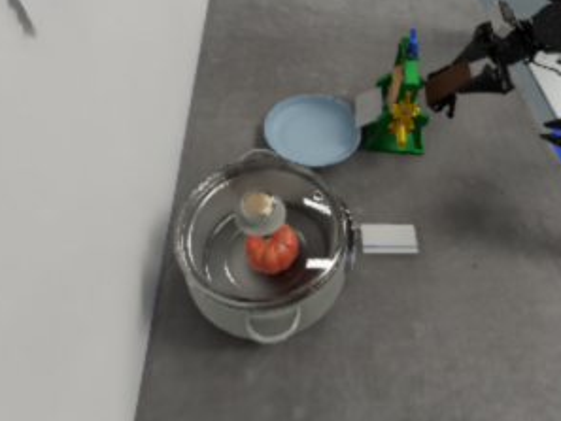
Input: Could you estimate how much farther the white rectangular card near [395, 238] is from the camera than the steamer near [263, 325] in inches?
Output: 5.8 in
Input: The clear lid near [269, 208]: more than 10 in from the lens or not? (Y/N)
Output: Y
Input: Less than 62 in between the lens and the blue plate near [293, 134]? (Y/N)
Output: Y
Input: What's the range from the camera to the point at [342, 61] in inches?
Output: 40.3 in
